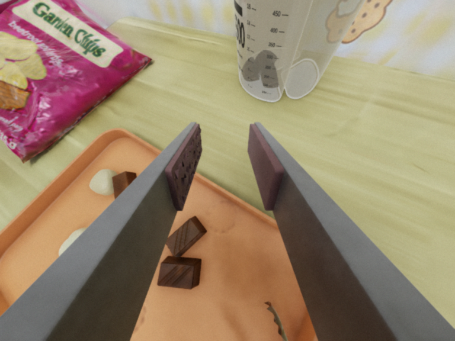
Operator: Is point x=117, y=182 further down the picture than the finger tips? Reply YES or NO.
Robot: YES.
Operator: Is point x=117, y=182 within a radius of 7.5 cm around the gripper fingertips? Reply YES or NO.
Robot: NO.
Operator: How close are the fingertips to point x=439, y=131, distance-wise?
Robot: Roughly 25.9 cm.
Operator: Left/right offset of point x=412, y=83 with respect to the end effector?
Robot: Right: 25.3 cm.
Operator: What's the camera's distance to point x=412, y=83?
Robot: Roughly 18.7 cm.
